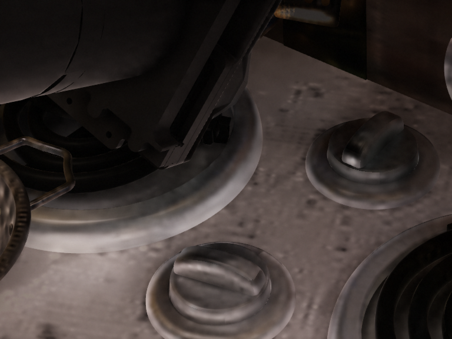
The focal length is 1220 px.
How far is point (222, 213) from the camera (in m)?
0.483
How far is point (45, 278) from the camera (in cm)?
45.9
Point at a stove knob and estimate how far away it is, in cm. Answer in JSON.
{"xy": [212, 292], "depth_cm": 43.2}
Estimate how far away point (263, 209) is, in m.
0.483
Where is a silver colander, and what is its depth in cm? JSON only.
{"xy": [13, 193], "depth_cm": 41.1}
